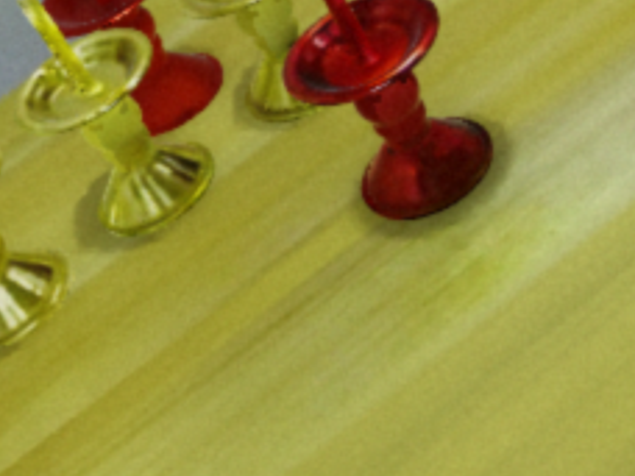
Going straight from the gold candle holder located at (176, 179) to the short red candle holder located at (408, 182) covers 136 mm.
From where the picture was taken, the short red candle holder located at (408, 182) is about 717 mm away.
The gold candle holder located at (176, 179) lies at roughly 798 mm from the camera.
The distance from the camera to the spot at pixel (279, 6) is 793 mm.
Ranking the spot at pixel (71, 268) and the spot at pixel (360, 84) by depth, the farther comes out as the spot at pixel (71, 268).
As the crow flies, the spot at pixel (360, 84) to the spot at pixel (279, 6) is 137 mm.
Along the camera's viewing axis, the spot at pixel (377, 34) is 704 mm out.
